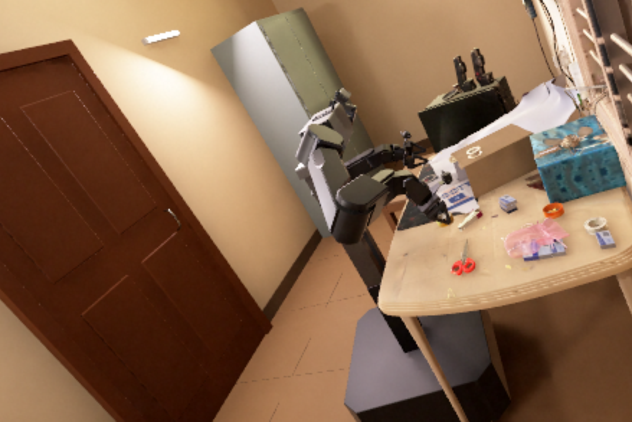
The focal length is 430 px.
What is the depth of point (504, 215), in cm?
140.0
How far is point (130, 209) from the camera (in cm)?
235.1
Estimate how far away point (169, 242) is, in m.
2.500
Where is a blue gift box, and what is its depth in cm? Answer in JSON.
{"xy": [576, 173], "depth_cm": 125.2}
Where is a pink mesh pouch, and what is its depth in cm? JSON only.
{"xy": [524, 239], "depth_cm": 120.4}
